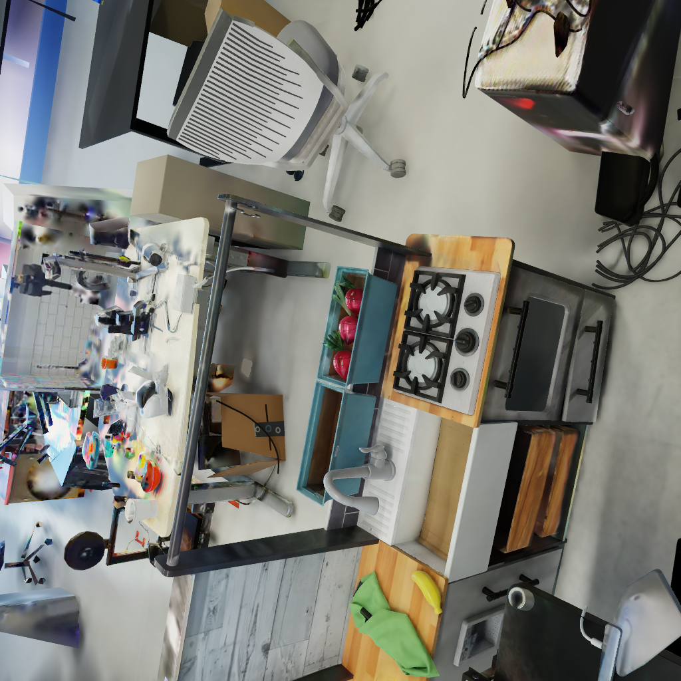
Query: How far into the scene is the point at column 427, row 197, counting from the camera (m)? Round it.
Result: 2.1 m.
Query: Estimate how far the oven drawer at column 596, row 319 lies from the toy radish at column 341, row 360 in the physical scene. (in m) Round it.
Result: 0.7 m.
Query: How far off is the toy radish at column 341, row 360 from whoever took this picture (m)? Round it.
Result: 1.2 m.
Query: What is the true 3D distance from the point at column 427, row 197 to the point at column 465, row 579 (m)? Round it.
Result: 1.3 m.
